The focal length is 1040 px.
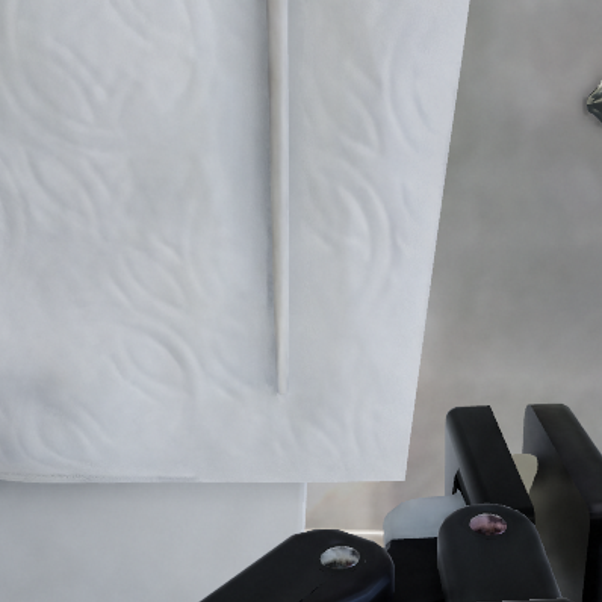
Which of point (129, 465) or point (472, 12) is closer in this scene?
point (129, 465)

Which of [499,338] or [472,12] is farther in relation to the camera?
[499,338]

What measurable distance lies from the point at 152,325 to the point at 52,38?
87mm

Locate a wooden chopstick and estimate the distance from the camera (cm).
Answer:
[280,244], 29.4 cm

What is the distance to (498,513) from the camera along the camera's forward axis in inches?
4.84

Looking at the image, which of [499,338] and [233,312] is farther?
[499,338]

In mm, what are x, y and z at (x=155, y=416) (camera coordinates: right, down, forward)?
(-45, 36, 322)

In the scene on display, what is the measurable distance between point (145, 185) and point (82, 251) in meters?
0.028

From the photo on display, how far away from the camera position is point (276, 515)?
1.126ft

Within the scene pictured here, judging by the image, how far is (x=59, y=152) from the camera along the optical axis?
0.942 ft

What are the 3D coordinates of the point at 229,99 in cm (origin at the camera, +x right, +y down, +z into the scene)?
(-1.9, -5.4, 28.0)

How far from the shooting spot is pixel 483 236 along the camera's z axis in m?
0.483

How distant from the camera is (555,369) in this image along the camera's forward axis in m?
0.514

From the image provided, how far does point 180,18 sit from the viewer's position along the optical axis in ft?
0.886

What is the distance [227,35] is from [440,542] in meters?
0.185

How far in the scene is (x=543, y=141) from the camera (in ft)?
1.520

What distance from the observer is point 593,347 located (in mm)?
508

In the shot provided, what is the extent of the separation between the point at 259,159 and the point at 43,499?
0.449ft
